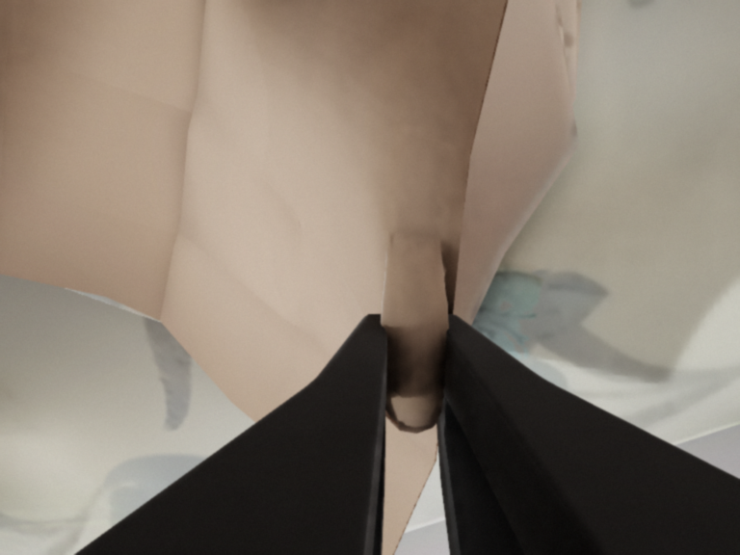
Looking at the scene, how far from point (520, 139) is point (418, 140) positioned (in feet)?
0.33

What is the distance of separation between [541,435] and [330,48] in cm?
8.1

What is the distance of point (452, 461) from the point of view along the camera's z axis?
0.09 meters

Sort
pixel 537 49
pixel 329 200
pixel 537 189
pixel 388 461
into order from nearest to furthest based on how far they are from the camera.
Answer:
pixel 329 200 → pixel 388 461 → pixel 537 49 → pixel 537 189

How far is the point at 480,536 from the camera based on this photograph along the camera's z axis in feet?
0.27

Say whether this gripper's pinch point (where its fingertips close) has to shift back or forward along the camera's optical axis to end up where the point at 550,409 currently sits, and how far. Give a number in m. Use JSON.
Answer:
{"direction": "back", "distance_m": 0.045}

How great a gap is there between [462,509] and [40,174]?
0.16 meters

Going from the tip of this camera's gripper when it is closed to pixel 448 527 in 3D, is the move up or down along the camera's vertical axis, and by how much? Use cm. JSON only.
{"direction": "down", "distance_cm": 2.4}

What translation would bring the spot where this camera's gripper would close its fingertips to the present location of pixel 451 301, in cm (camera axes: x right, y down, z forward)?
(0.6, -0.8, -0.6)

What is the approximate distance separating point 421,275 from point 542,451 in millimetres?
41

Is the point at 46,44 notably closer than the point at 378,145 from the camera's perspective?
No

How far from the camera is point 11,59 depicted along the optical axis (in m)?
0.17

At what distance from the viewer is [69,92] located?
169 mm

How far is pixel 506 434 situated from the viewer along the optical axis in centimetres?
5.7

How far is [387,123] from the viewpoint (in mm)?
98

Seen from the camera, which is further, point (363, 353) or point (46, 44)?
point (46, 44)

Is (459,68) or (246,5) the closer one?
(459,68)

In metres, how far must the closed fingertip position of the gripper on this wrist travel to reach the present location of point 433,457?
0.04

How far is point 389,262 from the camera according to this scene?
0.297ft

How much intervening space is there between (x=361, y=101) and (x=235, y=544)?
0.263ft

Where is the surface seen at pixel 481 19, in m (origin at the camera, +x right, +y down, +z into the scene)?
(0.016, -0.036, 0.089)

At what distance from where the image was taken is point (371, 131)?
0.10 meters

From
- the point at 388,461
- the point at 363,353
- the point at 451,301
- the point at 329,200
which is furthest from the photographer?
the point at 388,461

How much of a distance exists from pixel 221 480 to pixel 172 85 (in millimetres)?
141

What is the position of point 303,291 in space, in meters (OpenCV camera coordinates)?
(-0.016, 0.003, 0.154)

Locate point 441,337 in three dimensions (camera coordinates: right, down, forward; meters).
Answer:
(0.010, 0.008, 0.088)

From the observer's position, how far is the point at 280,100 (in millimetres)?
131
